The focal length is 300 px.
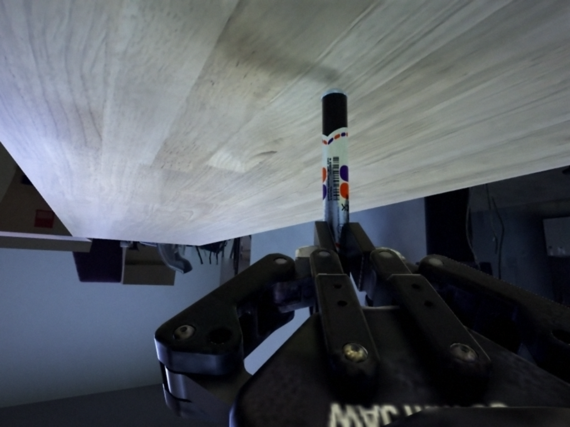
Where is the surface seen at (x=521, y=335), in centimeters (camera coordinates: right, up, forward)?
(7.3, -3.8, 9.3)

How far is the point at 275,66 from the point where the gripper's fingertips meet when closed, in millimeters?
108

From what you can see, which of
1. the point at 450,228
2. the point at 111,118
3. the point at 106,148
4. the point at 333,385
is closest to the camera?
the point at 333,385

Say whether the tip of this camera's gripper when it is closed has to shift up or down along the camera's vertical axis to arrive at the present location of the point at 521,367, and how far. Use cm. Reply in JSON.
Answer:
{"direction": "down", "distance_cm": 2.4}

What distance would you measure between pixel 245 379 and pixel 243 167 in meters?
0.295

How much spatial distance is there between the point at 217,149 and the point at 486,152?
0.265m

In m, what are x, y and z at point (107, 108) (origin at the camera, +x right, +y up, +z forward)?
(-0.137, 0.081, 0.233)

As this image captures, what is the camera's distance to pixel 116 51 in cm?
17.2

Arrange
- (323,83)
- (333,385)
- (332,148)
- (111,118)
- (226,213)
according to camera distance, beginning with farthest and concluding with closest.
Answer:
(226,213) > (111,118) > (323,83) > (332,148) > (333,385)

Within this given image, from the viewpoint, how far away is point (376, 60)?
0.569 ft

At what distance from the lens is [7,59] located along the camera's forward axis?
181 mm

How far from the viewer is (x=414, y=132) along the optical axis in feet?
0.843

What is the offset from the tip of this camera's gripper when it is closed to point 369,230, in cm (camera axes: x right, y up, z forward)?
(47.9, -8.8, 165.0)

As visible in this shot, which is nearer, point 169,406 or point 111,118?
point 169,406

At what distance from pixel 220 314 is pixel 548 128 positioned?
29.5 centimetres

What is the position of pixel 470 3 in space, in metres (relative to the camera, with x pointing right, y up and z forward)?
(0.083, 0.094, 0.136)

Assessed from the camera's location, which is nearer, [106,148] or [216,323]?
[216,323]

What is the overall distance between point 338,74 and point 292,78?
2.8 cm

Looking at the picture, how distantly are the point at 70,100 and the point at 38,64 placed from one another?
0.135 feet

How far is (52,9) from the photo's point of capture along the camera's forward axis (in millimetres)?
145

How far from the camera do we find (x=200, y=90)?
20.7 centimetres

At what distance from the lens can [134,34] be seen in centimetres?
15.9

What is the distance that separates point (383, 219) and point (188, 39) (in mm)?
1876

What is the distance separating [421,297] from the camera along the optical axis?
0.299 feet

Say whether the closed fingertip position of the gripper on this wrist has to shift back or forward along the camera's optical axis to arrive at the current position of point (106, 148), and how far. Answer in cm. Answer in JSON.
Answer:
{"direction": "forward", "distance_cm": 14.0}

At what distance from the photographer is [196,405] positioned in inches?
3.22

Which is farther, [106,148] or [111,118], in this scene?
[106,148]
